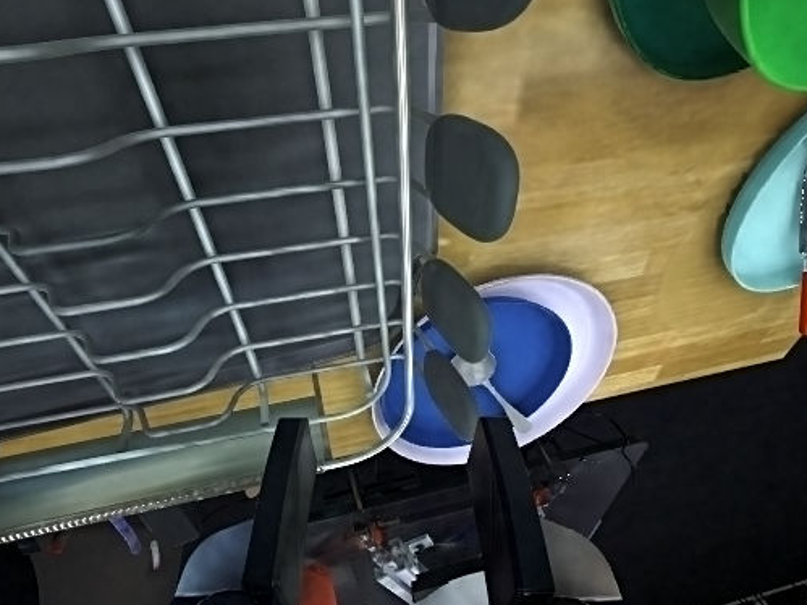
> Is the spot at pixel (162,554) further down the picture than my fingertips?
yes
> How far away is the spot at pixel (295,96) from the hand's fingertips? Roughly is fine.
18 cm
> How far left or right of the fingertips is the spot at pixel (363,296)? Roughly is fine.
2 cm to the left
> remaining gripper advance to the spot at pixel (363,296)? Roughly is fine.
18 cm
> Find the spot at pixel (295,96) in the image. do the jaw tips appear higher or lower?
lower
